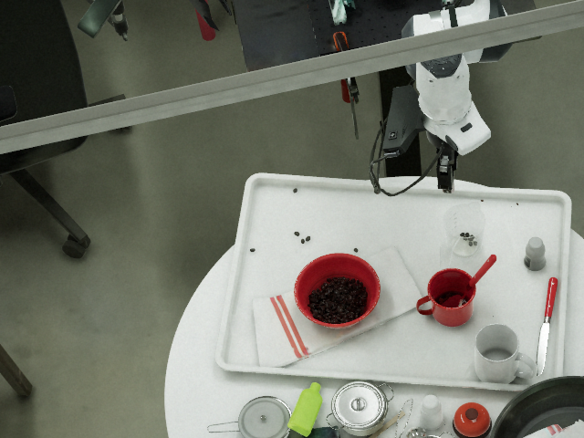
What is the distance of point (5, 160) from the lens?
395.2 cm

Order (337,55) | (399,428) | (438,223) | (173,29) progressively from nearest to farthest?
(337,55), (399,428), (438,223), (173,29)

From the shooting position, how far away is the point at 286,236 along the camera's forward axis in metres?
3.409

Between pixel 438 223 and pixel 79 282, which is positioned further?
pixel 79 282

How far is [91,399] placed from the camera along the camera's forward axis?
4.083 meters

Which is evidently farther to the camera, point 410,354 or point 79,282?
point 79,282

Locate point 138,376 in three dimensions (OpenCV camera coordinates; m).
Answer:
(-0.366, 0.375, 4.105)

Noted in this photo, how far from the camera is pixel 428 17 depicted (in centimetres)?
286.9

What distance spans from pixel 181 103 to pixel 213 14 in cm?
325.5

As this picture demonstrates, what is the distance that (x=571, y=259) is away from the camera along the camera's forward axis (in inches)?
130.88

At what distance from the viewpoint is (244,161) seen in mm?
4422

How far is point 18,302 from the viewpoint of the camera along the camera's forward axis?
13.949 ft

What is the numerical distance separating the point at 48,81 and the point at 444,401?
1381mm

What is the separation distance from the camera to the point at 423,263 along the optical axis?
3.345 metres

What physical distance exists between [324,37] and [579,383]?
866 millimetres

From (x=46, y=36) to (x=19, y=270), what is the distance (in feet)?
1.973

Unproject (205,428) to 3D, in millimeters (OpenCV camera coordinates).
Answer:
(-160, 388, 3199)
